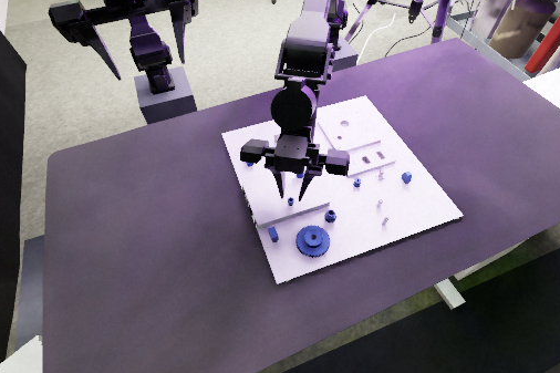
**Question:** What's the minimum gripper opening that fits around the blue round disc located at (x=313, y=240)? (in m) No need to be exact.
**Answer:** around 0.06 m

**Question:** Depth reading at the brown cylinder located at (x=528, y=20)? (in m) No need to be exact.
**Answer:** around 1.43 m

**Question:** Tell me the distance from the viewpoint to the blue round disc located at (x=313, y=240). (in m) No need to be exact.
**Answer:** around 0.56 m

